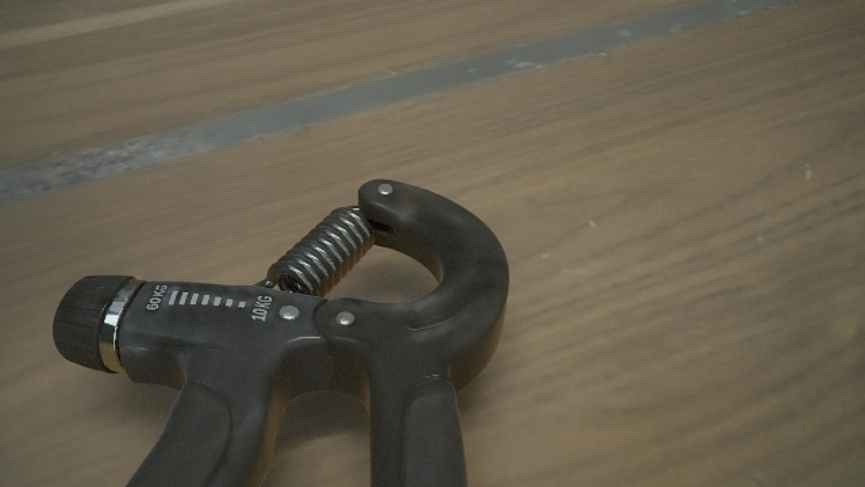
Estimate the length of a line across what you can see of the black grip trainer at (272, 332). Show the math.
True size ≈ 9.9 cm
Edge pixels: (53, 332), (501, 332)
Size in pixels = 501 − 53 = 448 px
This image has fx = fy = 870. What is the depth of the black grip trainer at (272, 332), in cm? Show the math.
Distance from the camera = focal length × true size / size in pixels = 870 × 9.9 / 448 = 19.2 cm
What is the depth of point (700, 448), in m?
0.220
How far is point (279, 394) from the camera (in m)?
0.186
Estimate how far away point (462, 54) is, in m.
0.353
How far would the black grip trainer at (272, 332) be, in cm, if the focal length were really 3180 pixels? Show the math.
Distance from the camera = focal length × true size / size in pixels = 3180 × 9.9 / 448 = 70.3 cm
